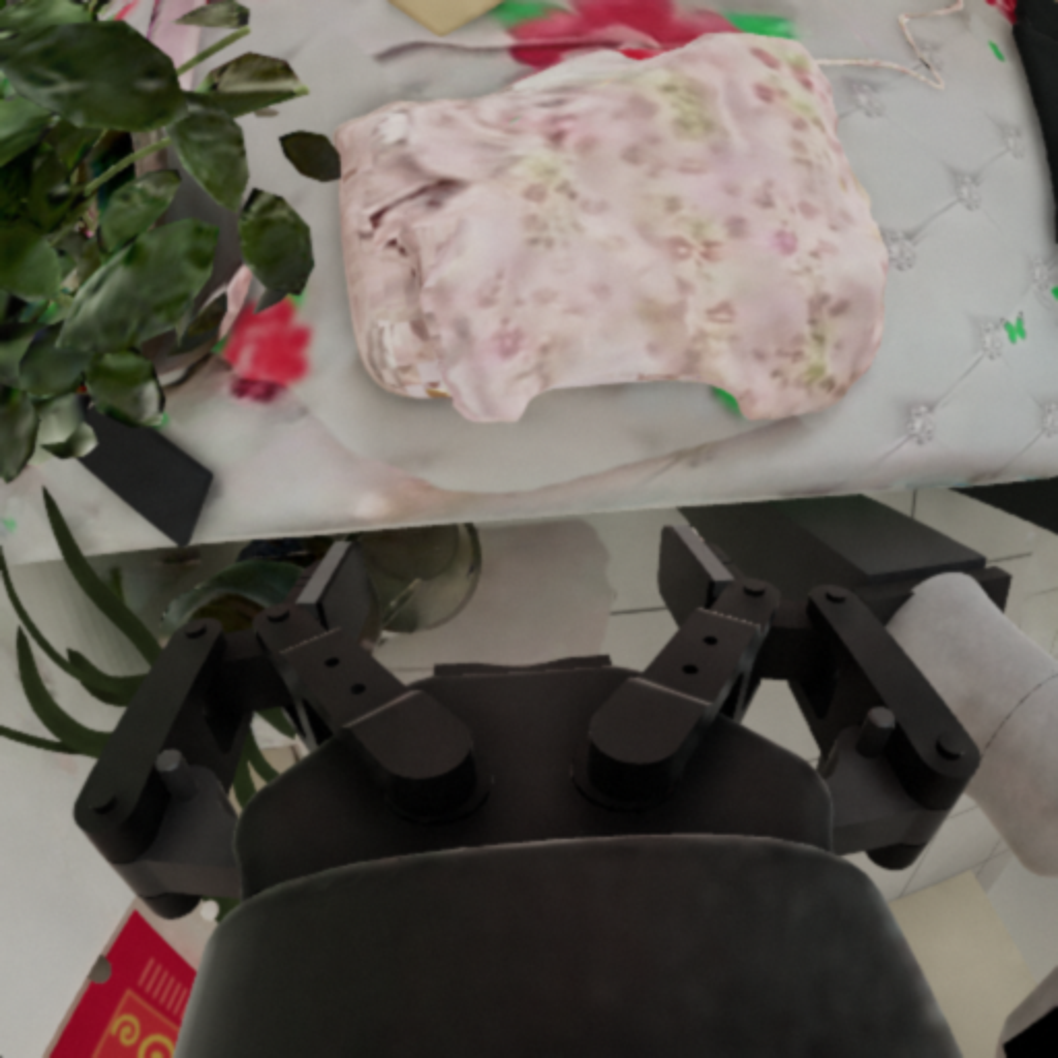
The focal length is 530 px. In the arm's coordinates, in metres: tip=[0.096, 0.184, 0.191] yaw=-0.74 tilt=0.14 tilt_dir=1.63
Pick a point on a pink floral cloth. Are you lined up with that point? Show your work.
Pink floral cloth: at (730, 182)
Where the gripper would land: (535, 452)
Offset right in the picture ≈ 0.115 m
Offset up in the picture ≈ 0.162 m
Picture right, in the arm's axes = (cos(yaw), sin(yaw)) = (cos(-0.74), sin(-0.74)) = (0.738, -0.674)
Picture up, in the arm's axes = (-sin(yaw), cos(yaw)) = (0.674, 0.738)
Move = offset right × picture right + offset up × picture up = 0.115 × (0.738, -0.674) + 0.162 × (0.674, 0.738) = (0.194, 0.042) m
Goal = tip + move = (0.096, 0.184) + (0.194, 0.042) = (0.290, 0.226) m
Distance to move = √(0.194² + 0.042²) = 0.198 m
Lined up (within 0.02 m)? 0.198 ≥ 0.02, so no
